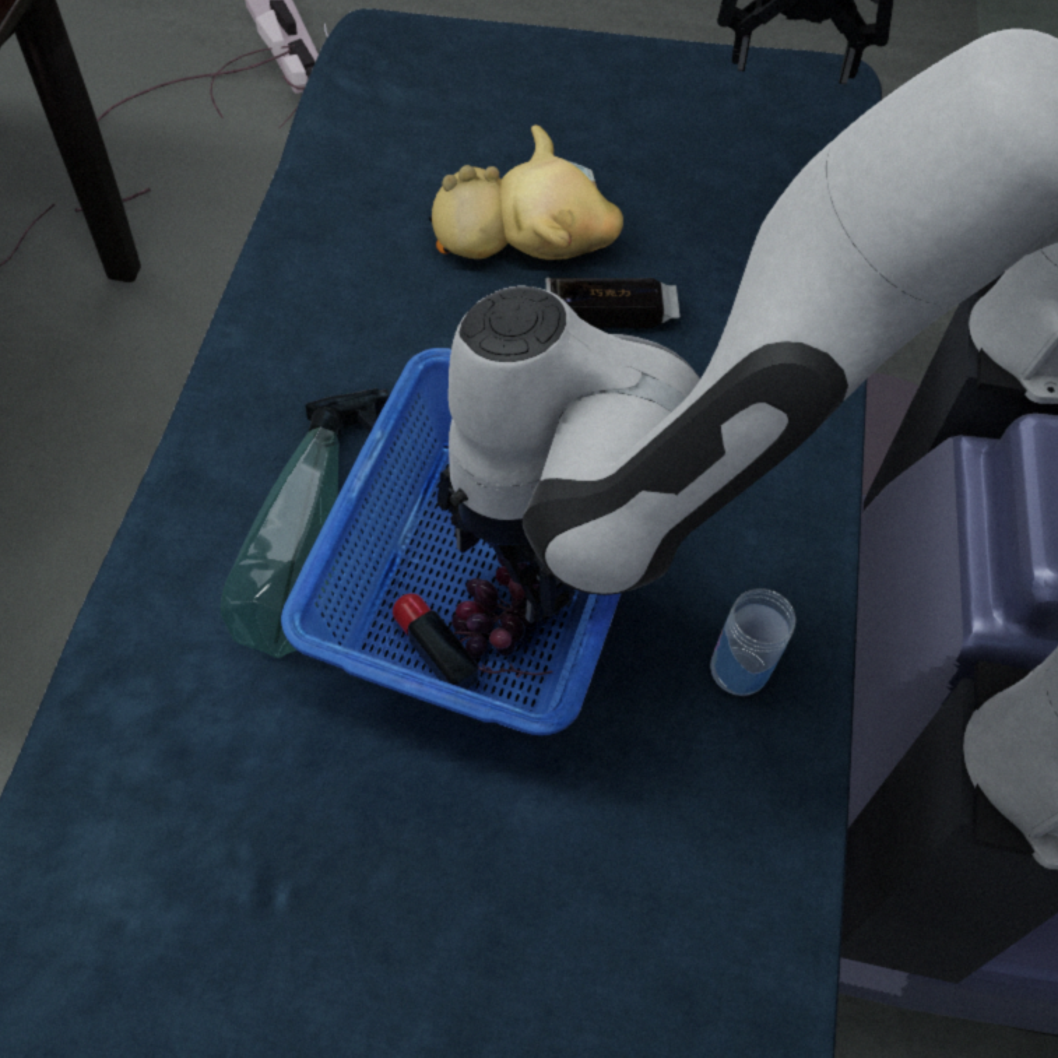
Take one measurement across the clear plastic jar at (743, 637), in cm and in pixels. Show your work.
Physical span ≈ 5.4 cm
Endpoints: (722, 627), (781, 656)
Span in the image = √((781 − 722)² + (656 − 627)²) = 66 px
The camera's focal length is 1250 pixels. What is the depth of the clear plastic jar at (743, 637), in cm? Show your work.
Depth = focal length × physical span / span in the image = 1250 × 5.4 / 66 = 102.3 cm
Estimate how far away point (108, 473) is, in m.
2.16
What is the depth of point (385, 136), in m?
1.52
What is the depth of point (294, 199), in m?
1.46
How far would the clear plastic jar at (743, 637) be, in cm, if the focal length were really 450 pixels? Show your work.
Depth = focal length × physical span / span in the image = 450 × 5.4 / 66 = 36.8 cm
